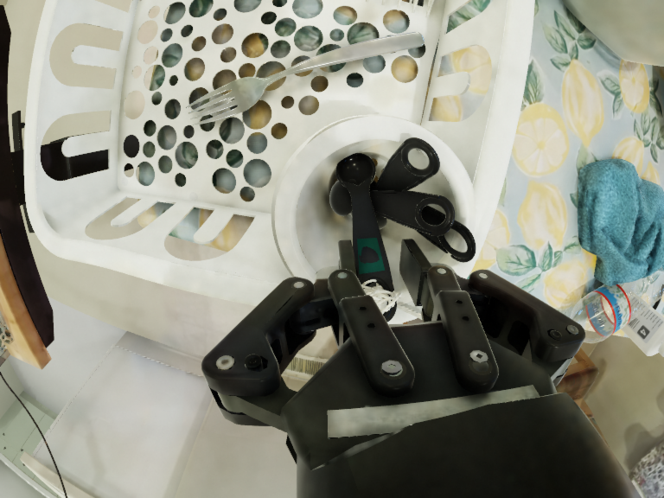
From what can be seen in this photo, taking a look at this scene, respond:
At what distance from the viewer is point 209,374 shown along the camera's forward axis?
0.076 metres

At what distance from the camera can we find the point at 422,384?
7.3 cm

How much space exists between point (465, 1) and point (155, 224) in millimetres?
297

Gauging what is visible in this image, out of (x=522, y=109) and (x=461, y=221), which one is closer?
(x=461, y=221)

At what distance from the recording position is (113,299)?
4.030 ft

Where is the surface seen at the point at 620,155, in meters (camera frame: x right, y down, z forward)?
(0.347, -0.113, 0.230)

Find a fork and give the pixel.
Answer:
(254, 90)

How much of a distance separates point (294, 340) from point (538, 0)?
0.369 meters

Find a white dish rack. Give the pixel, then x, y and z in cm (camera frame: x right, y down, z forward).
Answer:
(303, 229), at (-1.8, -1.2, 18.7)

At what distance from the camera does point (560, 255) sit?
282mm

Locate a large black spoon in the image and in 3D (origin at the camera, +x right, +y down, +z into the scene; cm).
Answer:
[399,169], at (4.0, -4.7, 17.1)

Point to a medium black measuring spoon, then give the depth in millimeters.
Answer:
(393, 209), 191 millimeters

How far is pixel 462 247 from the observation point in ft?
0.548

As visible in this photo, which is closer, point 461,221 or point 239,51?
point 461,221

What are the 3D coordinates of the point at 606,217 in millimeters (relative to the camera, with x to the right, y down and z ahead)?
(295, -34, 226)

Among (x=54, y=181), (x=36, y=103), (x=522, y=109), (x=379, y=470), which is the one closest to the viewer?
(x=379, y=470)

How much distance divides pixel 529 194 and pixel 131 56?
421mm

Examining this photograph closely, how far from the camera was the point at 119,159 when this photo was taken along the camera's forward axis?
0.244 meters

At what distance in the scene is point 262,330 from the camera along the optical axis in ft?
0.305

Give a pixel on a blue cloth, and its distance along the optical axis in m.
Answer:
(616, 211), 0.216 m

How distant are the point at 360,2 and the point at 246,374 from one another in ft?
0.891

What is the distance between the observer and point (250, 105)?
0.226 m
